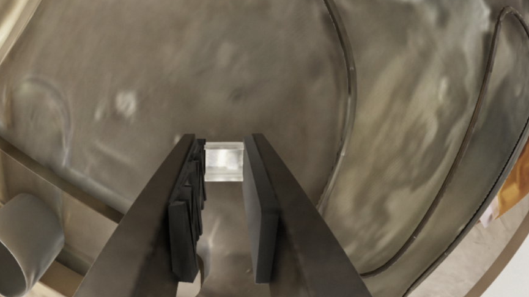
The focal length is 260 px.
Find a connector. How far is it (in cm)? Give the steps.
Pixel: (218, 168)
Endpoints: (224, 142), (224, 180)
Size in the image = 180 − 142 = 38 px
Actual size ≈ 1.3 cm
Distance from the camera = focal length × actual size ÷ size in the image = 260 × 1.3 ÷ 38 = 8.9 cm
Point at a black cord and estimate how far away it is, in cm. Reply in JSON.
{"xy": [375, 273], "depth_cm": 15.4}
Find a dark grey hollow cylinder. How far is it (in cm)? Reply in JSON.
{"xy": [30, 228], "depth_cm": 10.5}
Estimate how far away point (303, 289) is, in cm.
2.7
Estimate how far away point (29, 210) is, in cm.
11.1
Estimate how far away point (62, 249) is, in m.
0.14
